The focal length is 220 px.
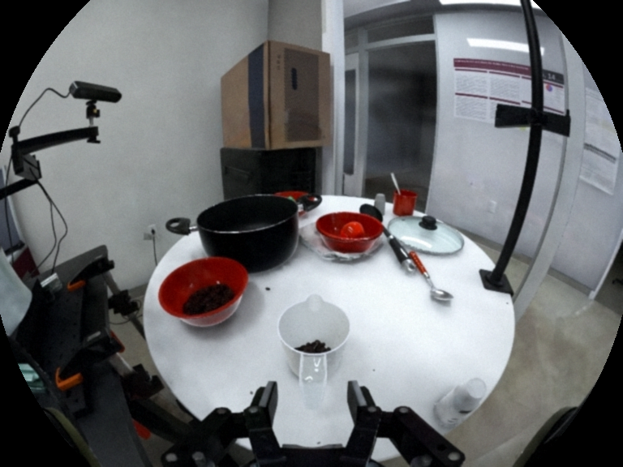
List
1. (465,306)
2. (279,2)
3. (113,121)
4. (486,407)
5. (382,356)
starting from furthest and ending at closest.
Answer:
1. (279,2)
2. (113,121)
3. (486,407)
4. (465,306)
5. (382,356)

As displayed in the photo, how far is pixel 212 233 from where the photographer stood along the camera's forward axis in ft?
1.30

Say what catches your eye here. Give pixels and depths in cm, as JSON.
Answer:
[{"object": "cardboard box", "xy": [256, 116], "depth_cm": 85.5}, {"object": "white shaker", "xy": [453, 407], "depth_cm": 15.3}, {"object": "glass pot lid", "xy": [448, 239], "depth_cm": 53.5}, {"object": "translucent measuring cup", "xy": [313, 327], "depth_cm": 28.6}, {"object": "red bowl", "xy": [364, 246], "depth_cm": 48.1}, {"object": "black cooking pot", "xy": [238, 230], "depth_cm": 62.0}]

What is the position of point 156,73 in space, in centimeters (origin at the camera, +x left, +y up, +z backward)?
(96.6, 99.6, -87.8)

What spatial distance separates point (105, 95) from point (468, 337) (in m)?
0.90

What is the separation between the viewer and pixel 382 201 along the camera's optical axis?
724mm

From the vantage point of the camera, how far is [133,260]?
3.945 ft

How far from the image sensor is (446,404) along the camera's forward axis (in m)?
0.17

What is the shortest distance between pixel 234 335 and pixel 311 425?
0.18 metres

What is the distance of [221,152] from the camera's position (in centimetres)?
121.7

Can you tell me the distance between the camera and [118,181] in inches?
38.84

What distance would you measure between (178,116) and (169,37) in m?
0.59

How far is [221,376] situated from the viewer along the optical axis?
0.783 ft

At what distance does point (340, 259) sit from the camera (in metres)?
0.48

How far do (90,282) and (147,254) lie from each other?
127.2 centimetres

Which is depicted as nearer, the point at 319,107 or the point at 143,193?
the point at 319,107

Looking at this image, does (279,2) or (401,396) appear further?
(279,2)

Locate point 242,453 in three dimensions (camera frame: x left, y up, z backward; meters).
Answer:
(0.268, -0.862, -0.529)
